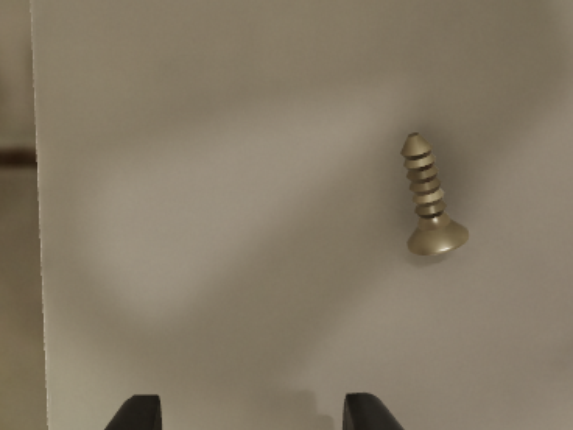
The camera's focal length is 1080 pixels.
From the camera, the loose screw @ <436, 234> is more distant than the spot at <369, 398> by 31 mm.
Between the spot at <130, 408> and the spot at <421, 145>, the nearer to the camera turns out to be the spot at <130, 408>.
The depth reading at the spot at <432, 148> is 134 mm.
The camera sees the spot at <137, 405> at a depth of 103 mm.
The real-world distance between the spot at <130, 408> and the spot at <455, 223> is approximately 54 mm.
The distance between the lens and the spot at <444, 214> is 137 mm.
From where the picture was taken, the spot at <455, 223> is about 138 mm away.
